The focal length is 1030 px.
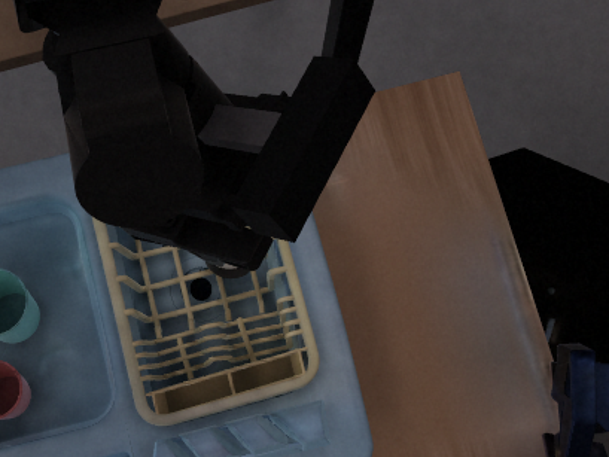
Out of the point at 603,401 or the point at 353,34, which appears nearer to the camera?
the point at 603,401

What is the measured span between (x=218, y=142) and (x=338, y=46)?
0.703 metres

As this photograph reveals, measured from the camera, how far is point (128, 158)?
435 mm

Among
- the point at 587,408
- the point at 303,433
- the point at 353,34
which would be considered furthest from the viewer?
the point at 353,34

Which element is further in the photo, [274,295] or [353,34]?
[353,34]

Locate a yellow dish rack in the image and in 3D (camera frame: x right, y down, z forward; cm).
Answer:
(267, 377), at (-2.7, 10.9, 75.0)

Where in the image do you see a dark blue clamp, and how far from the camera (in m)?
[575,378], 0.738 m

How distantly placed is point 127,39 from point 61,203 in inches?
12.63

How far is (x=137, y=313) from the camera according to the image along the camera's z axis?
0.725 meters

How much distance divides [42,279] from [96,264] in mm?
73

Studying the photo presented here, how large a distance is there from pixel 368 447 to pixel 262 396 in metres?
0.081

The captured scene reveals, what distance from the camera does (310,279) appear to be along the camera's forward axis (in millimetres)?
735

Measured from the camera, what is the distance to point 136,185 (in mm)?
447

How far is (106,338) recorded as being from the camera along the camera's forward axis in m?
0.721

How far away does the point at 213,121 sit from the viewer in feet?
1.716

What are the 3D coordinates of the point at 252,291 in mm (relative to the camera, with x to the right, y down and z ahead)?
(-40, 47, 778)

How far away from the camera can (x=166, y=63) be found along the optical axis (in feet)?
1.505

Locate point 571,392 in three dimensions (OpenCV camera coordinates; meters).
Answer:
(0.188, 0.116, 0.739)

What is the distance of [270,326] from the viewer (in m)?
0.758
